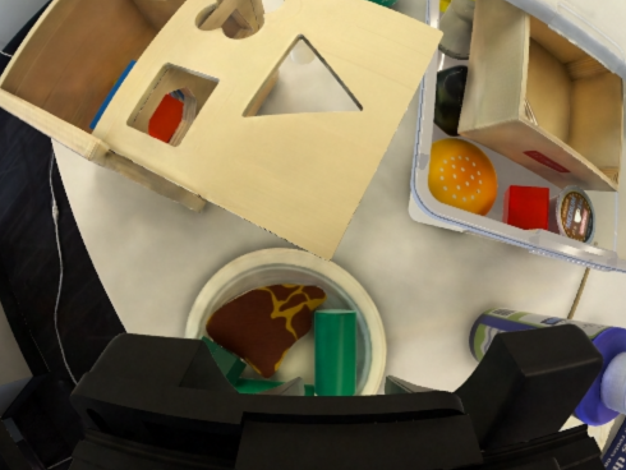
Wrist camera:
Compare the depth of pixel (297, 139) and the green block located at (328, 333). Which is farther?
the green block located at (328, 333)
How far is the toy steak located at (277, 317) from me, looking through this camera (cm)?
23.1 cm
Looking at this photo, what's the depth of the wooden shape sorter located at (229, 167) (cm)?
12.5 cm
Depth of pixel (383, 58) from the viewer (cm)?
12.8 cm
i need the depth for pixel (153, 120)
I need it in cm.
19.2 cm
